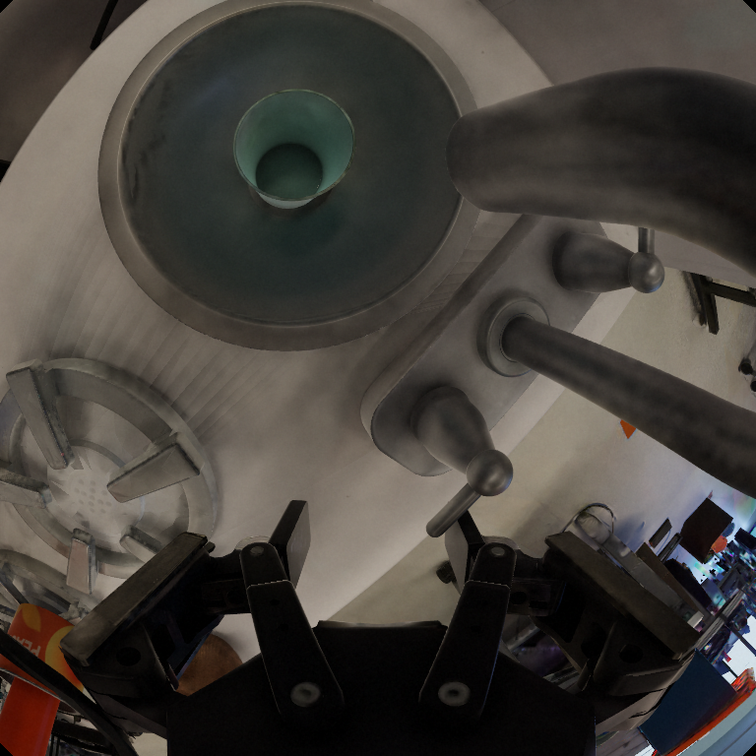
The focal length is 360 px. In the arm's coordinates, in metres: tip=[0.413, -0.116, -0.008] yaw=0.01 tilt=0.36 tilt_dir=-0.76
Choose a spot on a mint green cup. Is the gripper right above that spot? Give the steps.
Mint green cup: pixel (278, 150)
Spot straight below the gripper: (358, 472)
Gap right in the image ≈ -0.030 m
Gap up in the image ≈ 0.164 m
Image right, in the arm's axes = (cos(yaw), sin(yaw)) = (cos(0.01), sin(0.01)) = (1.000, 0.010)
Image up, in the arm's axes = (-sin(yaw), cos(yaw)) = (-0.010, 1.000)
Move = gap right · image right + gap up · image up = -0.030 · (1.000, 0.010) + 0.164 · (-0.010, 1.000) = (-0.032, 0.164) m
Goal = tip + move = (0.413, -0.116) + (-0.032, 0.164) = (0.381, 0.048) m
Length of the move = √((-0.032)² + 0.164²) = 0.167 m
Lined up (within 0.02 m)? 0.167 ≥ 0.02, so no
